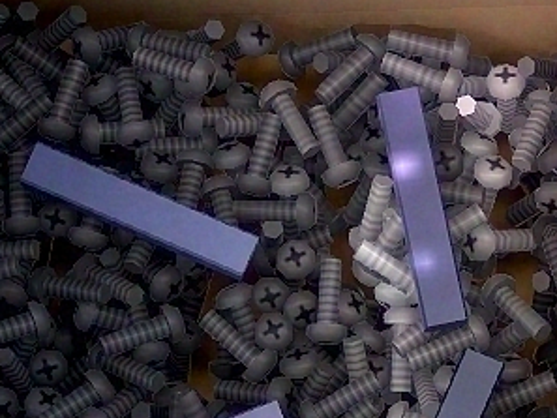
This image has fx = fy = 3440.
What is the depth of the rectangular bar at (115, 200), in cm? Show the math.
Actual size ≈ 5.1 cm
Edge pixels: (28, 163), (251, 259)
Size in pixels = √((251 - 28)² + (259 - 163)²) = 243 px
Distance from the camera = focal length · actual size / size in pixels = 3440 · 5.1 / 243 = 72.2 cm
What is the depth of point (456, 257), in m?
0.72
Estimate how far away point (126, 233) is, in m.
0.72
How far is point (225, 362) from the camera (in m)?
0.73
